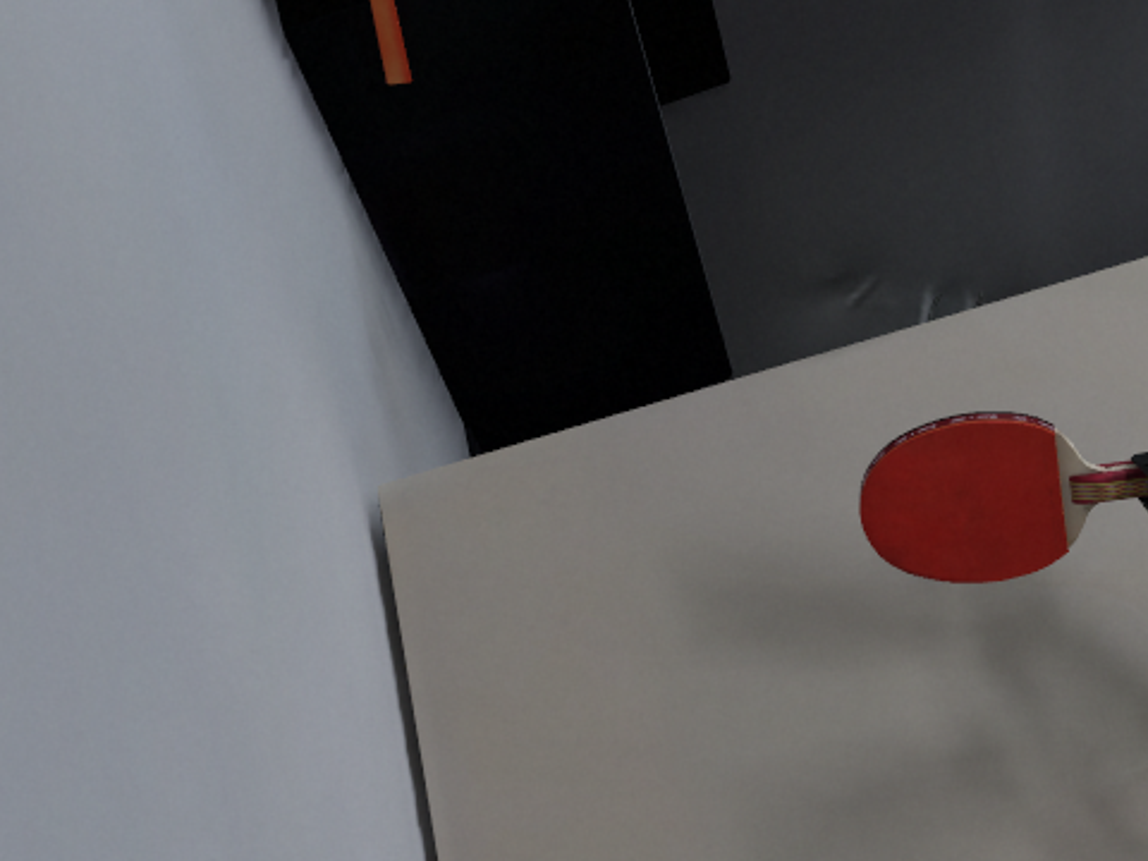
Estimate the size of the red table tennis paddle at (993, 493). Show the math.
Actual span ~ 19.9 cm
Opposite edges: (863, 526), (1130, 460)
Span in the image = sqrt((1130 - 863)**2 + (526 - 460)**2) = 275 px
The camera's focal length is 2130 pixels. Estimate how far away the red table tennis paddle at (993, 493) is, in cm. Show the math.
Depth = focal length * actual span / span in the image = 2130 * 19.9 / 275 = 154.1 cm
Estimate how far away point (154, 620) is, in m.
1.16
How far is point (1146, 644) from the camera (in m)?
1.67
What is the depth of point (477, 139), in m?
2.46
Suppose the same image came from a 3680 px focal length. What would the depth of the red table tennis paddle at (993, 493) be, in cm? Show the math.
Depth = focal length * actual span / span in the image = 3680 * 19.9 / 275 = 266.3 cm
